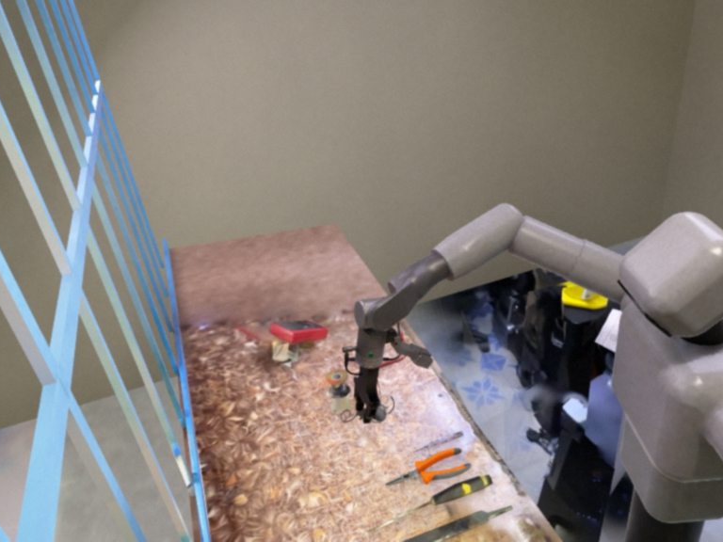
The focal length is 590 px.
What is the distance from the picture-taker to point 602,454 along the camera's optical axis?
2156mm

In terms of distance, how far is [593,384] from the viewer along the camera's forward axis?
2.05m

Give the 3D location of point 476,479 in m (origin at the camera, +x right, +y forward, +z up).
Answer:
(0.228, 1.170, -0.413)

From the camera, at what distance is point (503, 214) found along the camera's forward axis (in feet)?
3.88

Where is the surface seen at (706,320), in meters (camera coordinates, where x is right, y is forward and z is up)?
(0.488, 0.843, -0.070)

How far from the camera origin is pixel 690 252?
0.83 meters

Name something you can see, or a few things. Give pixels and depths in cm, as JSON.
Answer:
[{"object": "red multimeter", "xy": [303, 332], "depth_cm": 153.7}, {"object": "grey flat file", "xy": [479, 518], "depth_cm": 112.1}, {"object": "blue metal grille", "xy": [34, 515], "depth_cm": 40.8}]

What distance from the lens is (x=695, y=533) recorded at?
1.14 metres

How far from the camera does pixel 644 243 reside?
909 mm

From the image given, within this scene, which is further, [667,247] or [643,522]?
[643,522]

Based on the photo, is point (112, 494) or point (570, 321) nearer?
point (112, 494)

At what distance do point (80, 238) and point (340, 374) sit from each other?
72.1 cm

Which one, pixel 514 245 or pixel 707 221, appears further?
pixel 514 245

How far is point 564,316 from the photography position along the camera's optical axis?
7.475ft

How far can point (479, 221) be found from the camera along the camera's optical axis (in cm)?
118.2

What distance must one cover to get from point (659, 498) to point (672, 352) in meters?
0.30

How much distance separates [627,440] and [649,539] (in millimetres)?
213

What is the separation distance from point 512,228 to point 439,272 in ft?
0.57
